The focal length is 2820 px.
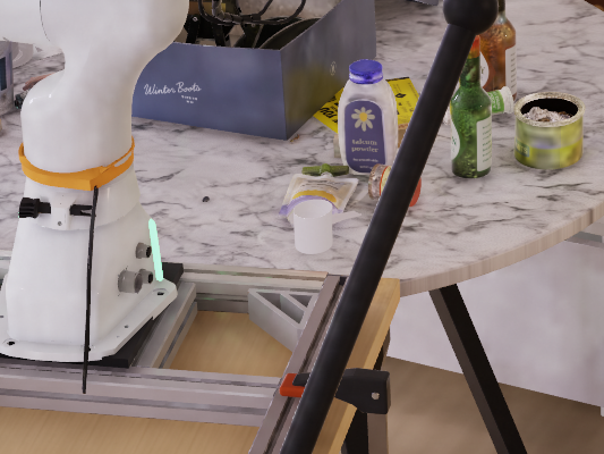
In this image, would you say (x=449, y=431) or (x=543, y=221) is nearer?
(x=543, y=221)

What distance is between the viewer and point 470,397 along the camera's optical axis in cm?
434.8

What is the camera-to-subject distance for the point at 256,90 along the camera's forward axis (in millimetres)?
3441

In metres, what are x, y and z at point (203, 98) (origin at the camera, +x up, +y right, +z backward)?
(0.159, -0.122, -3.478)

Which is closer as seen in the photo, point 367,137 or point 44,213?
point 44,213

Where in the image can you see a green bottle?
(469, 118)

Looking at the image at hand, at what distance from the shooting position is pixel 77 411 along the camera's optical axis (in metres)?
2.82

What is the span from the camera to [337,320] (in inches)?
100.50

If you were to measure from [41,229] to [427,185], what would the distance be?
642mm

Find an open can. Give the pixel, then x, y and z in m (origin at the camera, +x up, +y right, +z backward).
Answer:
[562, 112], at (0.138, 0.315, -3.405)

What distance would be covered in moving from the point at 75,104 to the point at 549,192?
0.73m

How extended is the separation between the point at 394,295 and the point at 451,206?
301 mm

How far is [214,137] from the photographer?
11.437ft

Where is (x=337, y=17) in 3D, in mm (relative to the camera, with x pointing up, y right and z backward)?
(262, 44, -3532)

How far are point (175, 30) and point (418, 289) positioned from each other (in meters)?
0.53

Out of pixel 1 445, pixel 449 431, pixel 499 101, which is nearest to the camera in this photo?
pixel 1 445

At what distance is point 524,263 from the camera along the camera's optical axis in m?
4.07

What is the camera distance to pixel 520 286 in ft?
13.42

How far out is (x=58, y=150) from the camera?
2825mm
